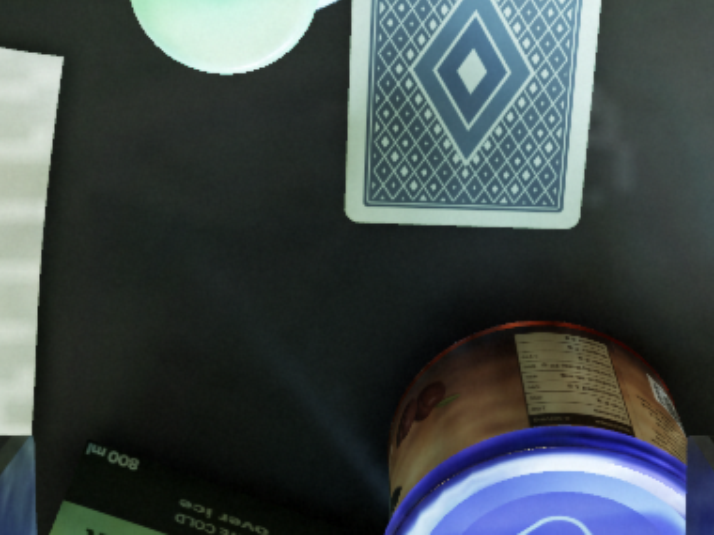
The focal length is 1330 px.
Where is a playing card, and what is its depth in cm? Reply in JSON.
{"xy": [495, 6], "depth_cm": 34.0}
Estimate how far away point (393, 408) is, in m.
0.380
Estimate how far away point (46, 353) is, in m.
0.375
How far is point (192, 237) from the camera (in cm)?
36.3
